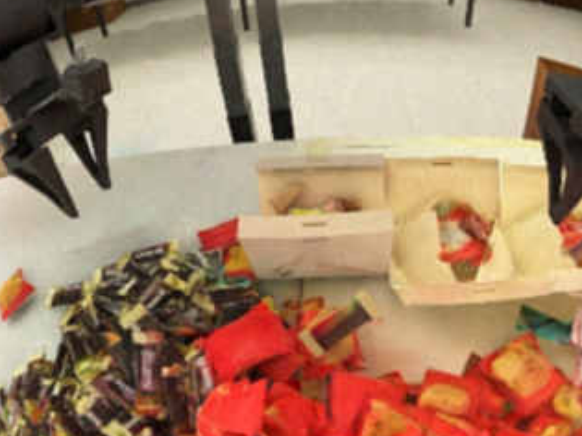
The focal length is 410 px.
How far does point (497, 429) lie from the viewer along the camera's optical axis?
24.6cm

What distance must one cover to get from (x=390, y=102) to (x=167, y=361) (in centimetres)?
189.1

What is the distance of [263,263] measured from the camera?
1.240 ft

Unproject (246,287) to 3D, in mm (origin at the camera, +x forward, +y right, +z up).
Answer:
(376, -42, -63)

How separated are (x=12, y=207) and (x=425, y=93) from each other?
1943 millimetres

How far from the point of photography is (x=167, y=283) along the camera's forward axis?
1.239 feet

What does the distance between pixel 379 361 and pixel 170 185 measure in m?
0.348

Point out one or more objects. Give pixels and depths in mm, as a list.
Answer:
- beige box [285,250]: 354 mm

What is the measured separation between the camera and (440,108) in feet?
6.242

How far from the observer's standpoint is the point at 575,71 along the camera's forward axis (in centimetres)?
114.8

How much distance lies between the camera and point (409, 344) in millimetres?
334

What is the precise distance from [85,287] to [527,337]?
17.79 inches

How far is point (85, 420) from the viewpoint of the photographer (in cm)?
26.9

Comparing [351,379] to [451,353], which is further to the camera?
[451,353]

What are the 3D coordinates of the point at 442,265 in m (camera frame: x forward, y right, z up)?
(0.342, 0.132, -0.040)

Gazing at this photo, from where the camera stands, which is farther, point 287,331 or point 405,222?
point 405,222

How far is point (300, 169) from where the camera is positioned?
414 millimetres

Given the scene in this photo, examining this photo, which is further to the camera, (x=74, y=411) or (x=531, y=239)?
(x=531, y=239)
